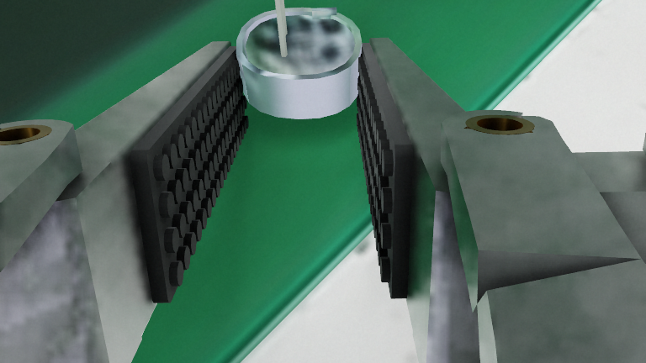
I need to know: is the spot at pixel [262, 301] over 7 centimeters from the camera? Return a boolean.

true

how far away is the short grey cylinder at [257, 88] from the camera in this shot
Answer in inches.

about 4.8 inches

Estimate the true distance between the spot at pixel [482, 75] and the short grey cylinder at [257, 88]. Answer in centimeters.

about 6.8 centimeters

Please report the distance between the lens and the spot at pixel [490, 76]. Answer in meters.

about 0.157 meters

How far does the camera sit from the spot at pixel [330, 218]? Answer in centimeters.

about 13.4 centimeters

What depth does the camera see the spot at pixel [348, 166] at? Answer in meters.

about 0.142 meters

